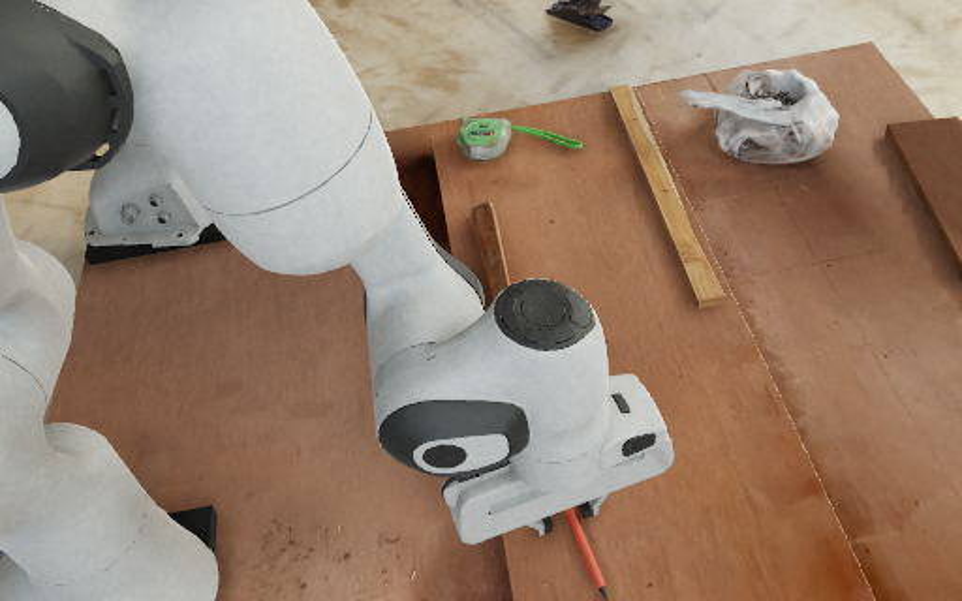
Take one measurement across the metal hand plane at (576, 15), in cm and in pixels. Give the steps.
Physical span ≈ 10.5 cm
Endpoints: (550, 15), (606, 15)
Span in pixels = 606 - 550 = 56 px
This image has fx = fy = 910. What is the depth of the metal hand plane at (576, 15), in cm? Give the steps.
Depth = focal length * physical span / span in pixels = 910 * 10.5 / 56 = 170.6 cm
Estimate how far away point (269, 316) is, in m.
1.15
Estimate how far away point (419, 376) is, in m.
0.65
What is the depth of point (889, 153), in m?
1.21
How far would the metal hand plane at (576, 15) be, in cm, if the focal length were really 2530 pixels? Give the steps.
Depth = focal length * physical span / span in pixels = 2530 * 10.5 / 56 = 474.4 cm
